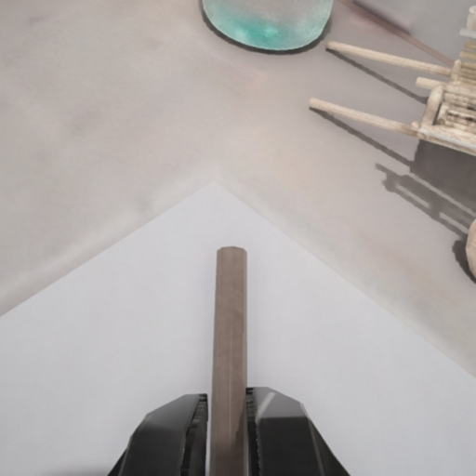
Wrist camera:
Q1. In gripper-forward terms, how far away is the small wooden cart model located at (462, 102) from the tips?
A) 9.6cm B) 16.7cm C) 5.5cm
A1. A

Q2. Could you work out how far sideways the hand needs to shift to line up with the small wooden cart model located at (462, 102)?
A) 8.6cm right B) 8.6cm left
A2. A

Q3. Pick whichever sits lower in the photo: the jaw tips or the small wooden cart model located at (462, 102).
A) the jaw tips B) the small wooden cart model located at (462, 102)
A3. A

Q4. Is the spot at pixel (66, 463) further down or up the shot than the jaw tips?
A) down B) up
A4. A

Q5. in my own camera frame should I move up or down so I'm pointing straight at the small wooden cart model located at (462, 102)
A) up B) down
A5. A

